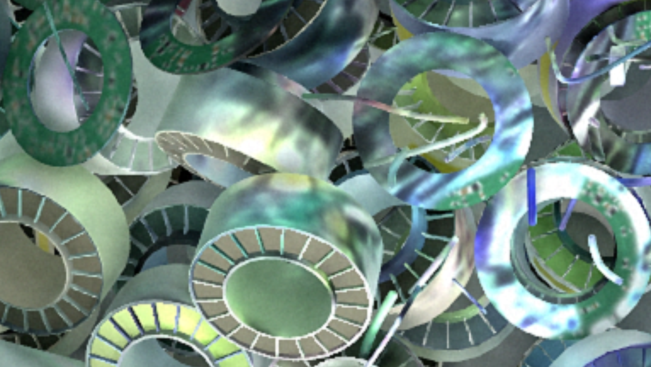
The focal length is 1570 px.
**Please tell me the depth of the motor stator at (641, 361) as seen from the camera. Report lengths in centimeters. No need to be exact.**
around 55 centimetres

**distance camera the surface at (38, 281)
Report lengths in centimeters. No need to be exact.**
around 62 centimetres

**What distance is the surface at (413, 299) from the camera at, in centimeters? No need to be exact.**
around 58 centimetres

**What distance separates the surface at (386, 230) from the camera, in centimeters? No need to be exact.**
around 64 centimetres

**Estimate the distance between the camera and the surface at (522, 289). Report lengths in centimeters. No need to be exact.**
around 58 centimetres

